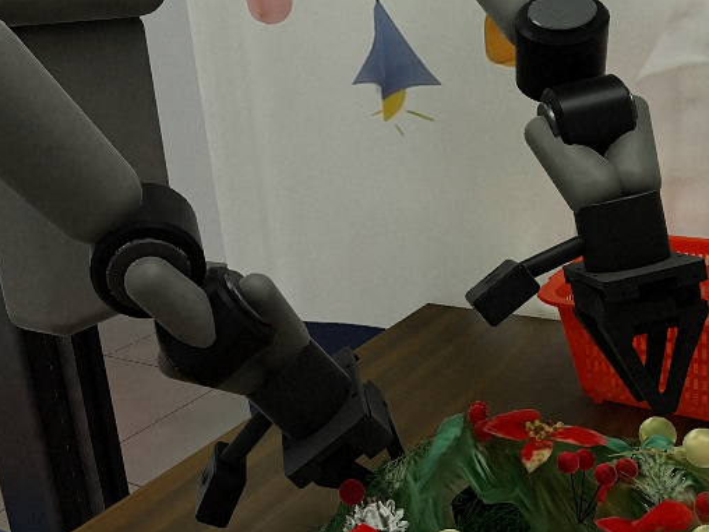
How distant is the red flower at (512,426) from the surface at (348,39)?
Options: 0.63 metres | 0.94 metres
0.63 metres

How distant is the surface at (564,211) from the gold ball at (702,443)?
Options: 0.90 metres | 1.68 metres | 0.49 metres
0.49 metres

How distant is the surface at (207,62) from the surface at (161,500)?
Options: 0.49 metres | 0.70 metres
0.70 metres

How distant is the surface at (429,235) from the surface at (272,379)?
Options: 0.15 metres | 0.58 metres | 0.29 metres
0.58 metres

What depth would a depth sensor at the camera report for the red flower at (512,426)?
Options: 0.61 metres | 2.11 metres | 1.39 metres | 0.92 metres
0.61 metres

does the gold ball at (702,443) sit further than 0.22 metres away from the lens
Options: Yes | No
Yes

